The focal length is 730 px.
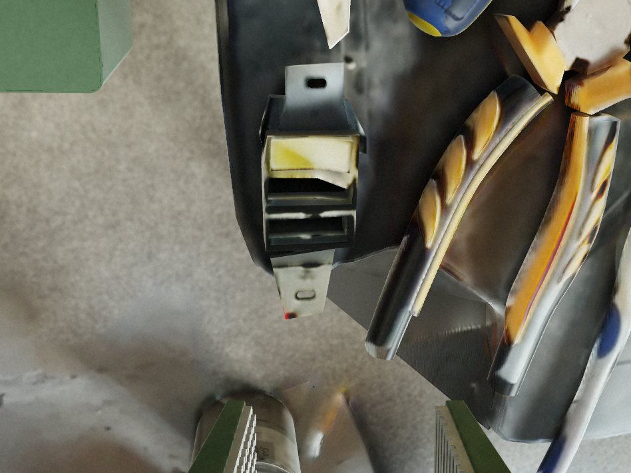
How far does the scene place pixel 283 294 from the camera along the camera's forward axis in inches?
10.63

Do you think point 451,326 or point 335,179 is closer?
point 335,179

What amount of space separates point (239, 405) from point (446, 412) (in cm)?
5.3

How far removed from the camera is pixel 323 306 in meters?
0.274

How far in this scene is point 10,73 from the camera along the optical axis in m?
0.587

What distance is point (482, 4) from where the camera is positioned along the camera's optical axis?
0.233 m

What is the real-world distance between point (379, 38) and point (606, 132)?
87mm

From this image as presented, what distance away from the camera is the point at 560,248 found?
0.275 meters

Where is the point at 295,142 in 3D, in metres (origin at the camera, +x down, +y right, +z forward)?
(-0.031, -0.006, 0.239)

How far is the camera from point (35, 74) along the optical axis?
1.935 ft

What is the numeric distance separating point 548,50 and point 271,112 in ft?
0.315

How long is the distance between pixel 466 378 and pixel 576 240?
0.357ft

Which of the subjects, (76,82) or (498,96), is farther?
(76,82)

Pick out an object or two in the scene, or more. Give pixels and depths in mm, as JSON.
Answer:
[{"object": "black switch module", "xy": [314, 138], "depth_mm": 239}]

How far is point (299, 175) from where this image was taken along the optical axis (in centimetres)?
24.6

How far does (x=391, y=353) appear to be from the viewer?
28.0cm

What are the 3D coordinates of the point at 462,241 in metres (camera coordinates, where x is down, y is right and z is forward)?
(0.002, 0.057, 0.283)

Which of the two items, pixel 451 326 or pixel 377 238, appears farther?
pixel 451 326
